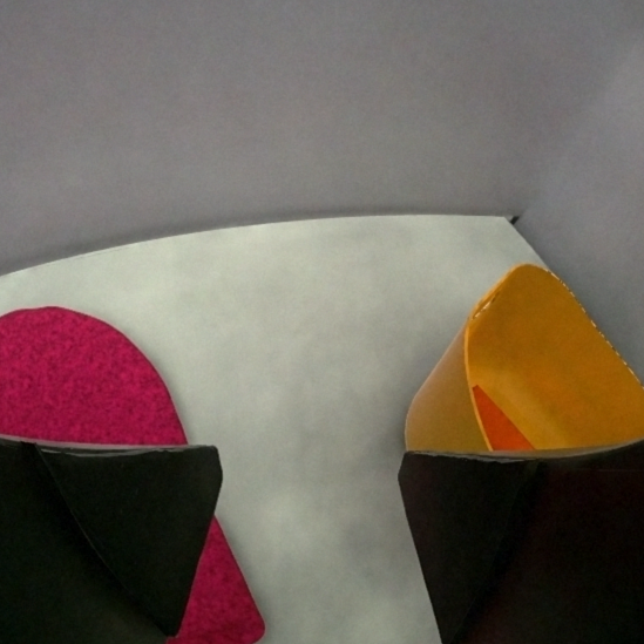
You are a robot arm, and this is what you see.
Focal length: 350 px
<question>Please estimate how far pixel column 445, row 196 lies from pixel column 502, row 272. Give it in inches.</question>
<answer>5.6 in</answer>
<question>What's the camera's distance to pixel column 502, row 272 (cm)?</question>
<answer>47.3 cm</answer>
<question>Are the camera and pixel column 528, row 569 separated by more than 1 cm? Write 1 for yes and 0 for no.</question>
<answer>1</answer>
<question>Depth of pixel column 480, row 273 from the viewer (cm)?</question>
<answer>45.3 cm</answer>
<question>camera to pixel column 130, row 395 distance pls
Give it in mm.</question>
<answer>231 mm</answer>
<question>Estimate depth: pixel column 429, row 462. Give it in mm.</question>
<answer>66 mm</answer>
